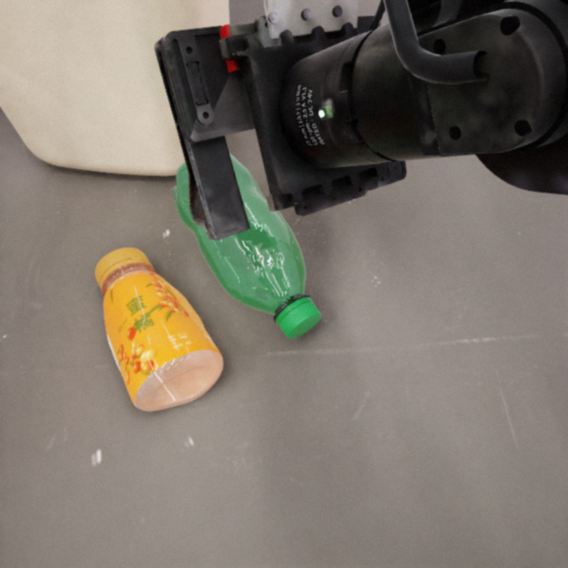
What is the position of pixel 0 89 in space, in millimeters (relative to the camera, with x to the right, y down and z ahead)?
(-214, -147, 368)

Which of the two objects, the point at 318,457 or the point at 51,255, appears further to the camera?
the point at 51,255

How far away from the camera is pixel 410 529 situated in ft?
1.015

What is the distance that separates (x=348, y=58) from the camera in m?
0.200

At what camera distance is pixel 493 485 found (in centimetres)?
32.3

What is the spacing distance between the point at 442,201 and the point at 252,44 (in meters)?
0.270

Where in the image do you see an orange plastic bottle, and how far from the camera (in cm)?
[140, 331], 30.5 cm

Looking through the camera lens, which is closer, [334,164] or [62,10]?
[334,164]

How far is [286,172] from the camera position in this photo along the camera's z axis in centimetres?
25.1

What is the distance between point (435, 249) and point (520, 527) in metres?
0.215

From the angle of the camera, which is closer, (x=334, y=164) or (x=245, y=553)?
(x=334, y=164)

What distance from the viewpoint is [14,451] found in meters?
0.328

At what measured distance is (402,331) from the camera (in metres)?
0.379

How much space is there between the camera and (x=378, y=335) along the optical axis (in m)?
0.377

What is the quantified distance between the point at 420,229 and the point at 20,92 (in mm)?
338

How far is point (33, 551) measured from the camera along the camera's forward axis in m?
0.299

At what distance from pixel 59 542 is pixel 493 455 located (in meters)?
0.287

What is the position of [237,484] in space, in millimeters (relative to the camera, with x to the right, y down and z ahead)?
(-31, 132, 321)
